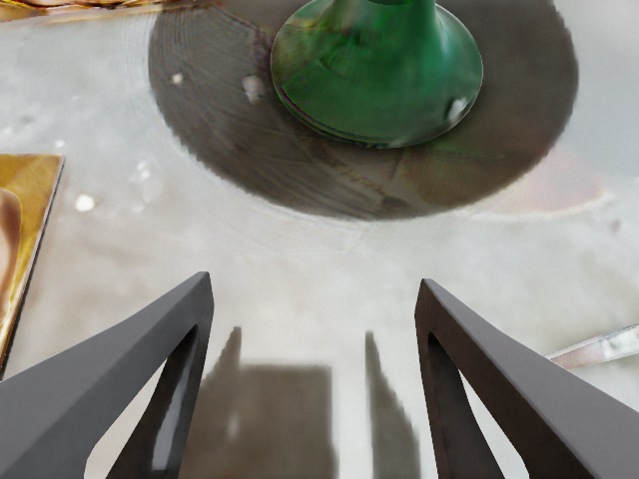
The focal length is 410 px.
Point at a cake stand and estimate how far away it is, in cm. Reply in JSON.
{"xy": [370, 98], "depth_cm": 24.0}
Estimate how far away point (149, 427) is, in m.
0.09
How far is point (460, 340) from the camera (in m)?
0.08
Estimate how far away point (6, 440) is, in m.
0.05
